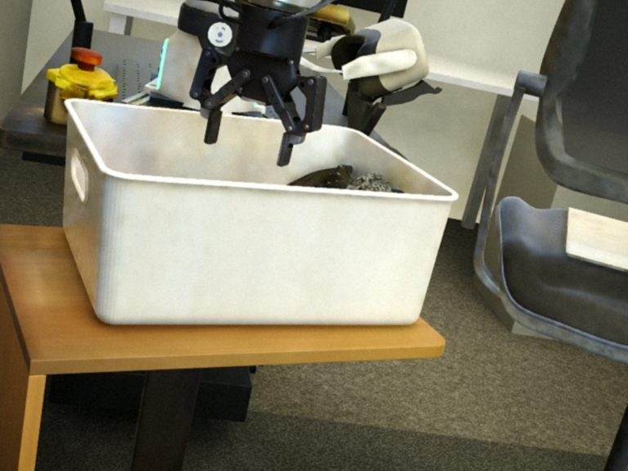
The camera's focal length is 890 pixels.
camera to the white basket at pixel (226, 250) distance pls
[A] 34 inches [B] 23 inches
A
Next, the distance between the white rectangular board at pixel (603, 233) and the point at (94, 183).
[A] 29 inches [B] 17 inches
A
What's the straight distance from the white basket at pixel (226, 250) over to the headset at pixel (368, 60)?
[A] 38 inches [B] 69 inches [C] 21 inches [D] 12 inches
C
Is the point at (526, 79) farther from the camera than the white rectangular board at pixel (603, 233), or is it the other way around?
[A] the white rectangular board at pixel (603, 233) [B] the point at (526, 79)
A
Which has the larger depth value, the headset at pixel (368, 60) or the point at (232, 124)?
[A] the point at (232, 124) [B] the headset at pixel (368, 60)
B
quick q: the point at (571, 400) under 80 inches from the cam?
[A] No [B] Yes
A
Depth reading at the point at (584, 416)?
[A] 28 inches [B] 99 inches [C] 53 inches [D] 15 inches
B
Estimate, in the real 3D scene, the distance from the point at (544, 157) to the point at (232, 124).
[A] 22 inches [B] 15 inches [C] 11 inches [D] 7 inches
B
